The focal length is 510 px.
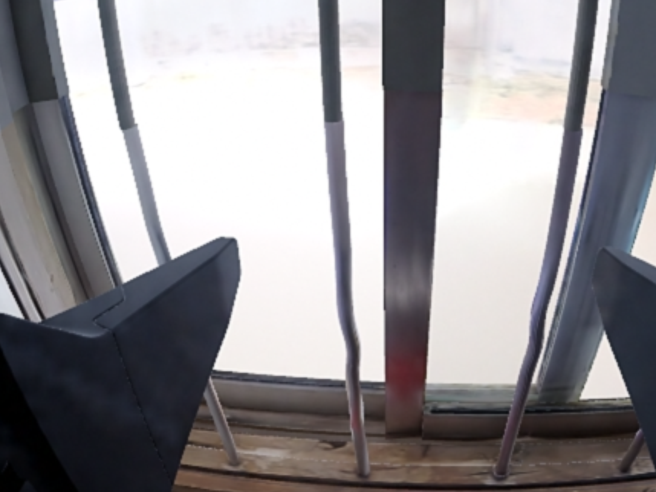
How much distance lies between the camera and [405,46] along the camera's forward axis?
0.363 m

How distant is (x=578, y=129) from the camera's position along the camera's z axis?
300mm

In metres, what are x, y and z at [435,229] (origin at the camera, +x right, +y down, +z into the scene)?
(0.097, -0.015, 0.457)

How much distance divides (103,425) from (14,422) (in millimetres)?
16

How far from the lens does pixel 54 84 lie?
0.464 m

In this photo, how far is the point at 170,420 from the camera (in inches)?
3.46

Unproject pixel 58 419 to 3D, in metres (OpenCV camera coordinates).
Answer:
(-0.036, 0.022, 0.058)

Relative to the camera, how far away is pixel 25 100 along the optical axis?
18.66 inches

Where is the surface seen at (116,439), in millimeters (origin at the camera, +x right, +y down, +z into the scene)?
(-34, 30, 71)

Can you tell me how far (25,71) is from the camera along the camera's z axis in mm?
459

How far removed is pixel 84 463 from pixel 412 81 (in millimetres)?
366

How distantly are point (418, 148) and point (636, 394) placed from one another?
344mm

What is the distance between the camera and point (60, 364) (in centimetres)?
5.9

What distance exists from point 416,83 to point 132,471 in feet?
1.176

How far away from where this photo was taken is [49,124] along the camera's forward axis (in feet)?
1.617

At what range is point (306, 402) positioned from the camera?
0.667 m
